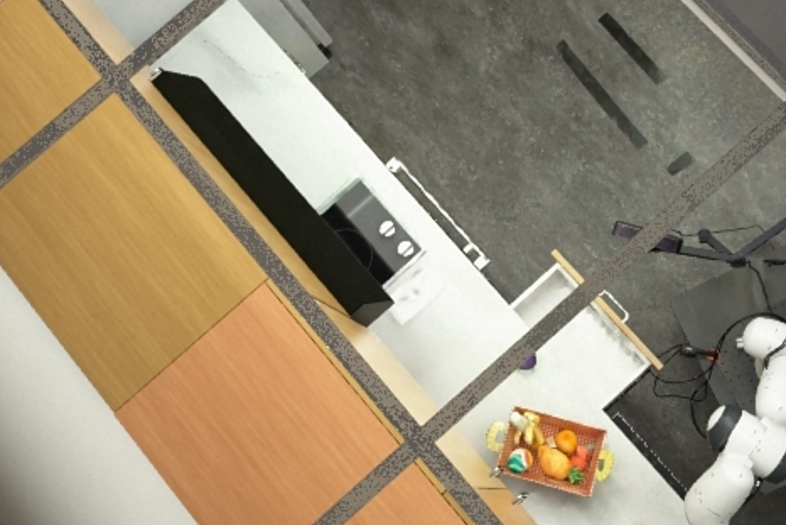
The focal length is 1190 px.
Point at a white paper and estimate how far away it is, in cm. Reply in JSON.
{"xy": [405, 294], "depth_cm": 332.8}
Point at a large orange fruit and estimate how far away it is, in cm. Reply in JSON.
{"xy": [554, 458], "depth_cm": 310.9}
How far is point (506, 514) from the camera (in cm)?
234.3
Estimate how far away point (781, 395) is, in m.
2.691
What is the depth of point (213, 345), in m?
2.056
